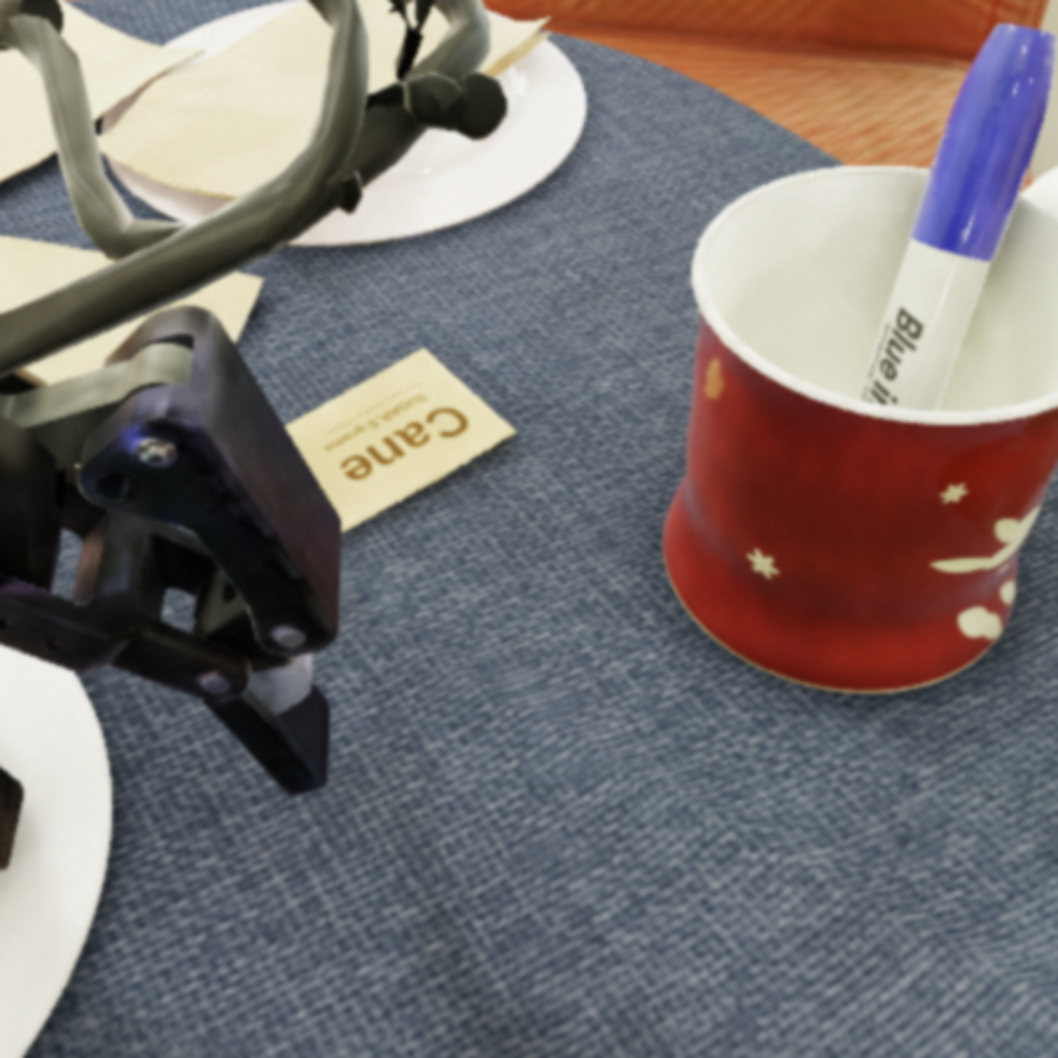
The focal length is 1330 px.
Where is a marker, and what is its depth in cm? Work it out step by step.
Position in the image: (914, 349)
Opposite edges: (883, 317), (959, 343)
Size in the image = sqrt((959 - 883)^2 + (343 - 317)^2) = 80 px
True size: about 1.9 cm
Depth = focal length * true size / size in the image = 1330 * 1.9 / 80 = 31.6 cm
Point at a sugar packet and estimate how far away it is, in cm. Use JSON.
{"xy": [395, 458], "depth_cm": 38.2}
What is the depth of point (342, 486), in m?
0.375
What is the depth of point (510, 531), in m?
0.367
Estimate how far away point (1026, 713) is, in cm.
32.1
